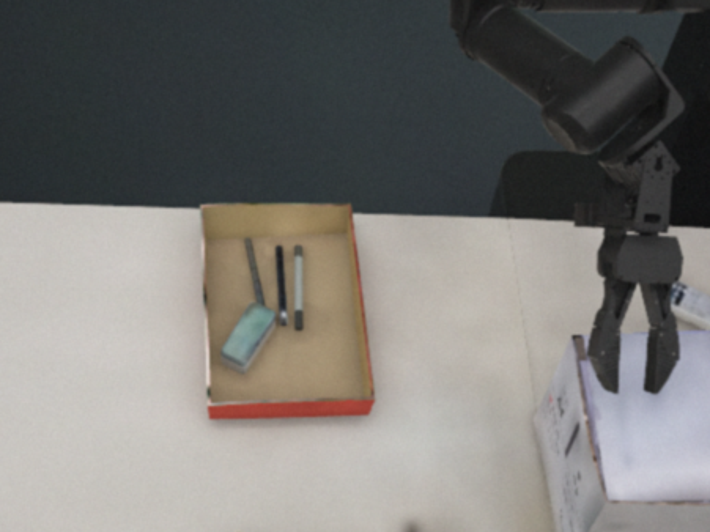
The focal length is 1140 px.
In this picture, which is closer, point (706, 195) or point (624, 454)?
point (624, 454)

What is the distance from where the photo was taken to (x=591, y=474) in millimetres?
1342

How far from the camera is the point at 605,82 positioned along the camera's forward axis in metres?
1.244

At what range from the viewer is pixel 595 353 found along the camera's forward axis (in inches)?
51.15

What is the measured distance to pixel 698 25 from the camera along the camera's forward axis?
1922 mm

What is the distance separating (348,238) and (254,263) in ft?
0.491

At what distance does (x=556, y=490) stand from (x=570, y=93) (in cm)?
54.8

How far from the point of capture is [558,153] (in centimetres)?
248.2

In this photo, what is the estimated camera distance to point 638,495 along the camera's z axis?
1.330 m

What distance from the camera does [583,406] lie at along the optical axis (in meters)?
1.368

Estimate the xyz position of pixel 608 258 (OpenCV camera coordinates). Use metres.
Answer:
(0.291, -0.008, 1.310)

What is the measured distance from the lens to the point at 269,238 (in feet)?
5.734

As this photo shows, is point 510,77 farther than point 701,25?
No

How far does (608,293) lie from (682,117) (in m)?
0.793

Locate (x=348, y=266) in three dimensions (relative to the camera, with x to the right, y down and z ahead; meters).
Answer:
(-0.010, 0.001, 1.728)

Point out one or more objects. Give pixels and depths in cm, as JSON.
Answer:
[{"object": "teal-topped rectangular block", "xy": [243, 345], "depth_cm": 159.4}, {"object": "shallow open cardboard box", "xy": [284, 376], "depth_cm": 161.0}]

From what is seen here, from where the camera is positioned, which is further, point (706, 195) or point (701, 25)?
point (706, 195)

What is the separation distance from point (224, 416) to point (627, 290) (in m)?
0.579
